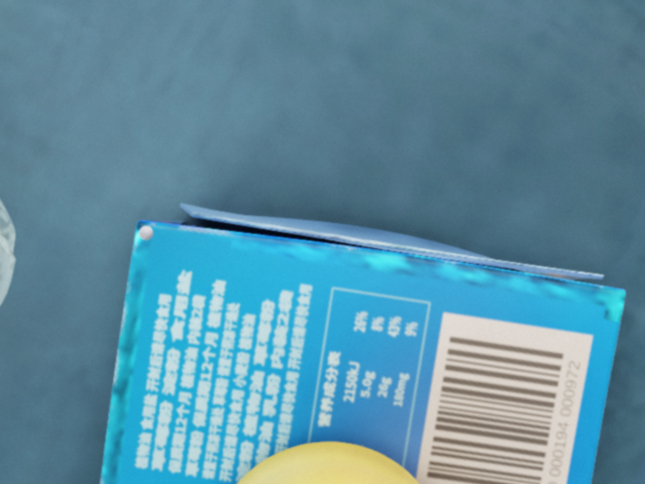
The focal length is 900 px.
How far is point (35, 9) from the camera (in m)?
0.213
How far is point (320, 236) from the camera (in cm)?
17.6
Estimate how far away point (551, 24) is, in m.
0.217
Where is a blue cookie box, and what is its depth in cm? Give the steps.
Position in the image: (543, 347)
Edges: (113, 377), (598, 440)
Size in the image = √((598 − 113)² + (440 − 377)²) = 489 px
Physical size ≈ 9.6 cm
Depth = focal length × physical size / size in the image = 900 × 9.6 / 489 = 17.7 cm
